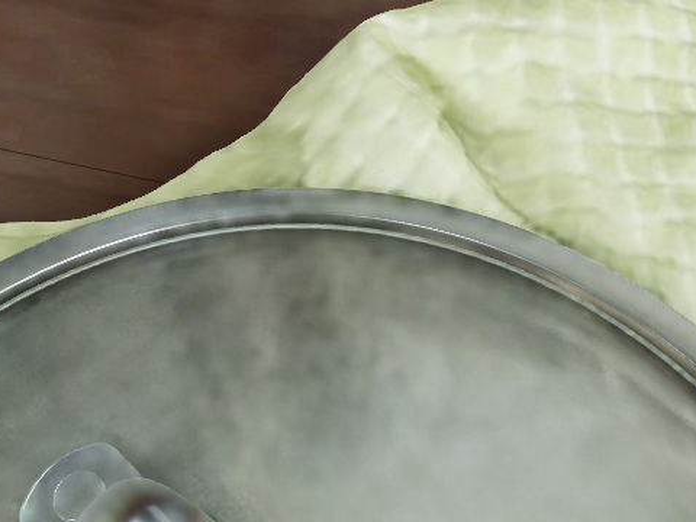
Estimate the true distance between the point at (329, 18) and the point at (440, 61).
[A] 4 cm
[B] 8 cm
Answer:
[B]
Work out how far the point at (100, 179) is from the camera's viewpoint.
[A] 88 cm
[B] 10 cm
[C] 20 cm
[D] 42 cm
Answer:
[C]
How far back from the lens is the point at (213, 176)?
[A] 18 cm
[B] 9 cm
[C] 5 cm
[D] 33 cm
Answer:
[A]
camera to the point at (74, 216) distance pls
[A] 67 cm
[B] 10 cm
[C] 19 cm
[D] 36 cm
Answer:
[C]
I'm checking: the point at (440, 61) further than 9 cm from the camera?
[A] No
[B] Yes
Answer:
[B]
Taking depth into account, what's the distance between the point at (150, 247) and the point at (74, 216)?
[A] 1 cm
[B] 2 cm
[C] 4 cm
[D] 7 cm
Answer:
[C]
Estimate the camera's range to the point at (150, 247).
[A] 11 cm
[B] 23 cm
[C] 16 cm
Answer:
[C]
